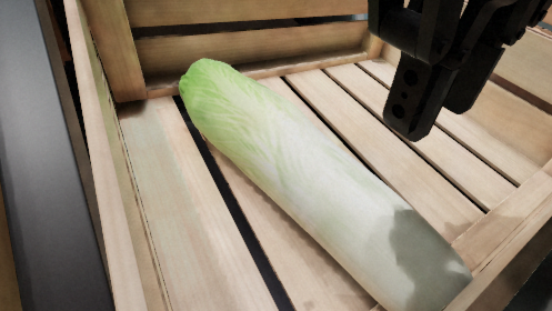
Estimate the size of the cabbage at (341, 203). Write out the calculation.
Real size ≈ 28.0 cm
Opposite edges: (194, 63), (447, 304)
Size in pixels = √((447 - 194)² + (304 - 63)²) = 349 px
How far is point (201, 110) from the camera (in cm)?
26.8
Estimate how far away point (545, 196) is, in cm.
30.9
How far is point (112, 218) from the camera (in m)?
0.087
